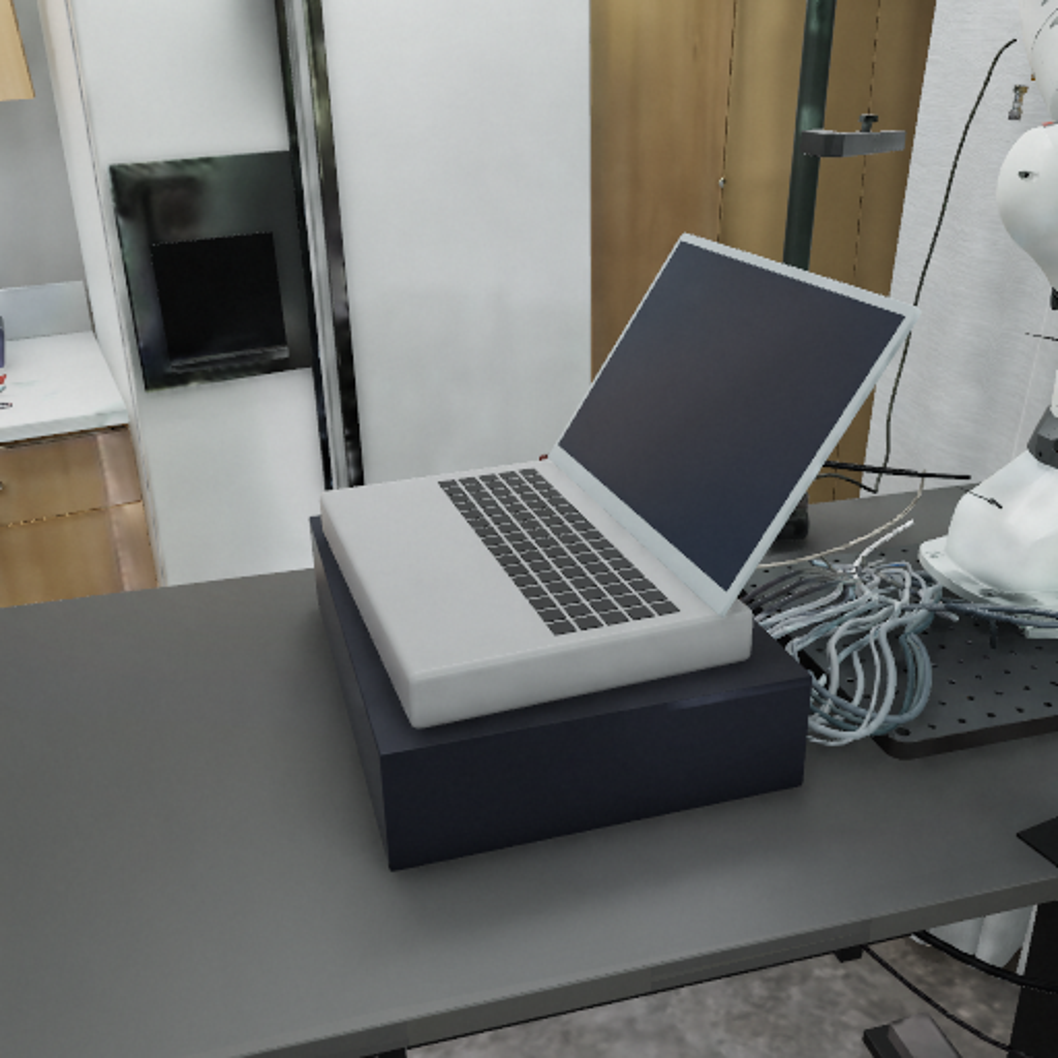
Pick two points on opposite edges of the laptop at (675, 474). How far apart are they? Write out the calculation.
Physical size: about 41.6 cm
Edges: (390, 679), (911, 305)
Size in pixels = sqrt((911 - 390)^2 + (679 - 305)^2) = 641 px
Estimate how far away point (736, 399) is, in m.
0.84
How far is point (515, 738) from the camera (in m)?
0.72
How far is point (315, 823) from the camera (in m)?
0.78
